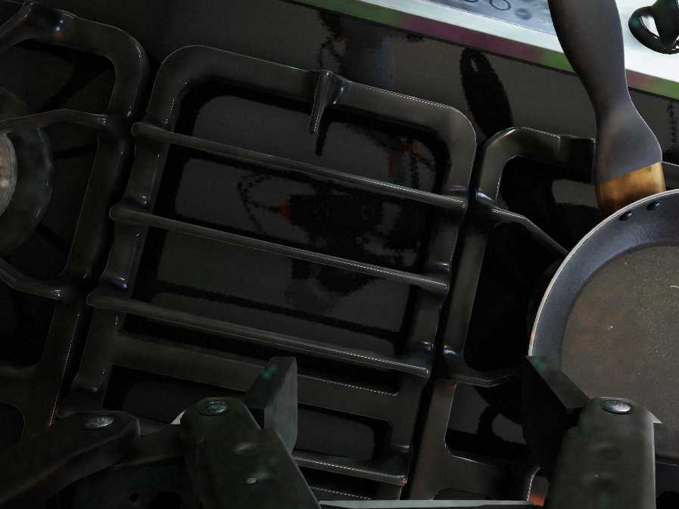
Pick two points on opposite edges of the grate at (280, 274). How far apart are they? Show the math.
True size ≈ 20.8 cm
Edge pixels: (114, 231), (439, 316)
Apparent size = sqrt((439 - 114)^2 + (316 - 231)^2) = 336 px
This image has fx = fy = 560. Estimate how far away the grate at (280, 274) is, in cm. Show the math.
Distance from the camera = focal length * true size / apparent size = 560 * 20.8 / 336 = 34.7 cm
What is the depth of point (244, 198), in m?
0.379
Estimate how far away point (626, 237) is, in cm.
33.1
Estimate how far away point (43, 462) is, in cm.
8.2
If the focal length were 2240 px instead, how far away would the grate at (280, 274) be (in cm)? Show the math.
Distance from the camera = focal length * true size / apparent size = 2240 * 20.8 / 336 = 138.7 cm
